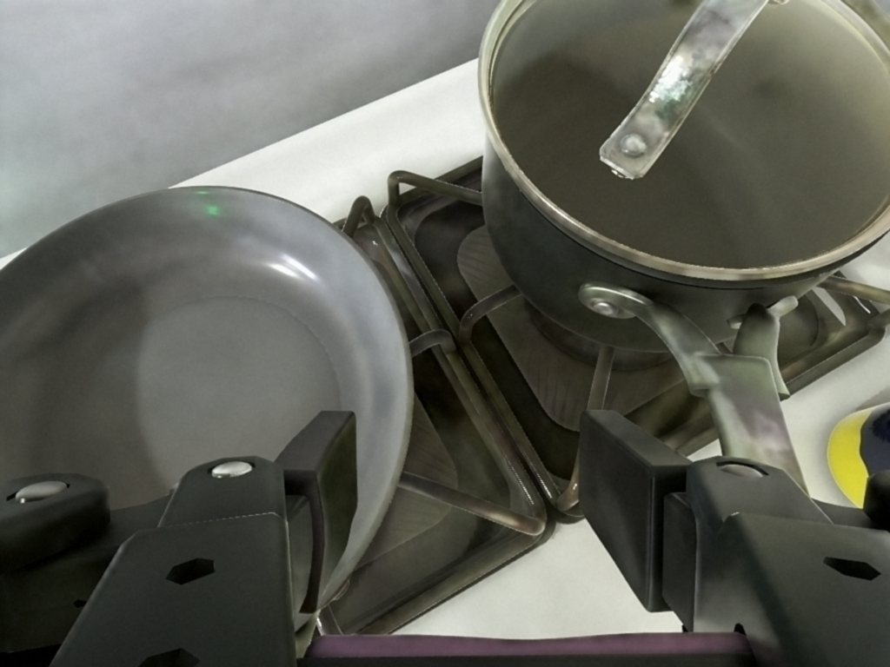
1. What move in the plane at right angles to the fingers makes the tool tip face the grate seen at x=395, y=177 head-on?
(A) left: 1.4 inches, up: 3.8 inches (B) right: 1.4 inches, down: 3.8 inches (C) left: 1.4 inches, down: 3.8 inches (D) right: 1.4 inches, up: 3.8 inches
A
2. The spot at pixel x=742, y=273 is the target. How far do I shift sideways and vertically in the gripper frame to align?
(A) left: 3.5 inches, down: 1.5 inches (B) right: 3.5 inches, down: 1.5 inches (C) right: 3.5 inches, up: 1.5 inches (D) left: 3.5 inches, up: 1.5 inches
C
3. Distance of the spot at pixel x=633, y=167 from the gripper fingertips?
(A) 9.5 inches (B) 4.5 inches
B
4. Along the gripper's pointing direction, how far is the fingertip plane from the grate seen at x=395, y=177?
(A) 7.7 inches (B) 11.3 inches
A
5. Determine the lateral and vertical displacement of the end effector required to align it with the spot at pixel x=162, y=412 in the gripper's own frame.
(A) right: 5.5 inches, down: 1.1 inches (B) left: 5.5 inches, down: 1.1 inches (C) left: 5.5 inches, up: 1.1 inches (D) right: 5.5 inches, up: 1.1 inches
B
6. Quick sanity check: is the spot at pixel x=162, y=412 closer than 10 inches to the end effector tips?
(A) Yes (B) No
A
